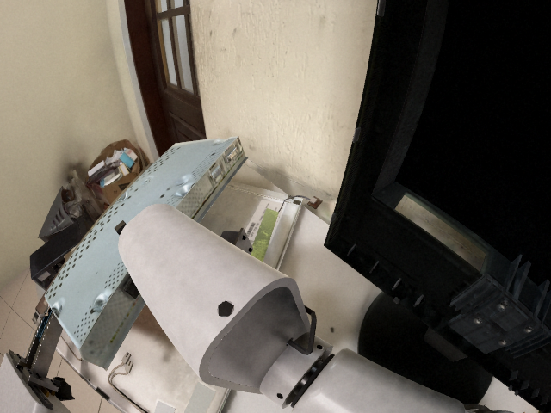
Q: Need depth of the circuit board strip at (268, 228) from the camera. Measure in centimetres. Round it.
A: 28 cm
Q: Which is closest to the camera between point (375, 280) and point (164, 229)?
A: point (164, 229)
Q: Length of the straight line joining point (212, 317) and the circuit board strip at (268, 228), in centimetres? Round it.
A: 22 cm
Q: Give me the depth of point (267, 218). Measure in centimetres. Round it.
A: 29 cm
